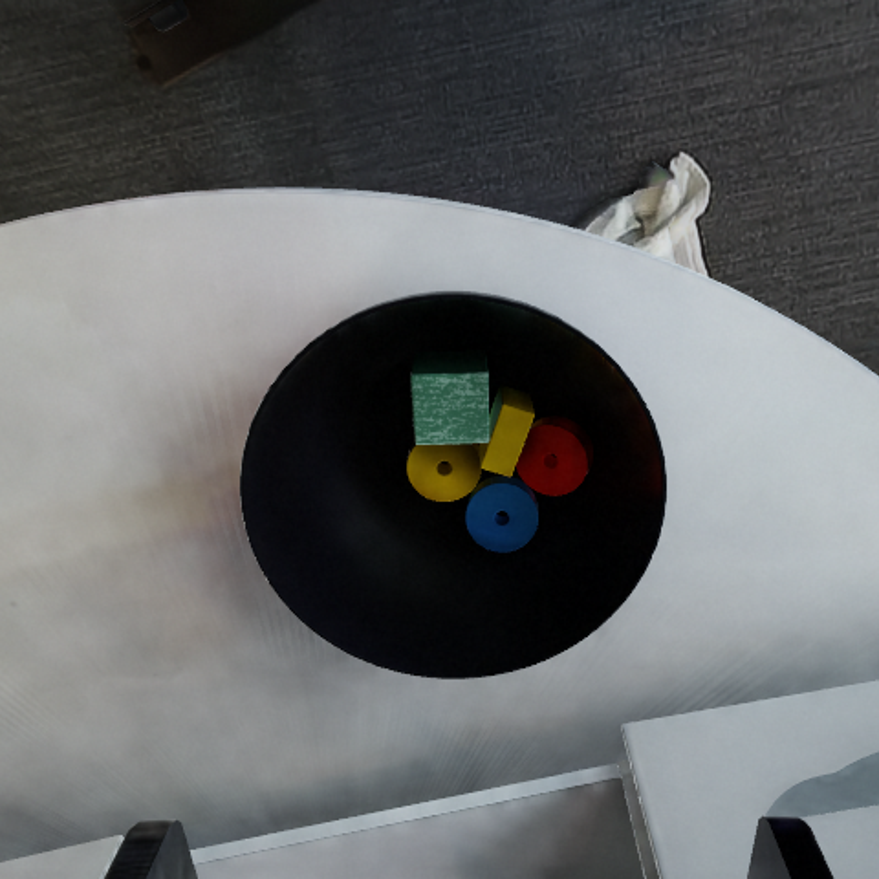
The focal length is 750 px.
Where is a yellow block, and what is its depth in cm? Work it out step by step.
Position in the image: (506, 442)
Endpoints: (492, 472), (519, 391)
Span in pixels = √((519 - 492)² + (472 - 391)²) = 85 px
True span ≈ 4.0 cm
Distance = focal length × true span / span in pixels = 750 × 4.0 / 85 = 35.3 cm
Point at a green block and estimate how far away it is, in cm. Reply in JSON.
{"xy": [464, 379], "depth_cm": 31.3}
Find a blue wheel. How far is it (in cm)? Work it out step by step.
Position in the image: (515, 489)
Endpoints: (465, 514), (538, 514)
Span in pixels = 538 - 465 = 73 px
True span ≈ 3.5 cm
Distance = focal length × true span / span in pixels = 750 × 3.5 / 73 = 36.0 cm
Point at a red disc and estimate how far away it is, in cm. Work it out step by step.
Position in the image: (563, 466)
Endpoints: (538, 491), (573, 421)
Span in pixels = √((573 - 538)² + (491 - 421)²) = 78 px
True span ≈ 3.7 cm
Distance = focal length × true span / span in pixels = 750 × 3.7 / 78 = 35.6 cm
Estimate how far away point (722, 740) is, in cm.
32.8
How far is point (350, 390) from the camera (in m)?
0.344
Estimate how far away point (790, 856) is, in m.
0.100
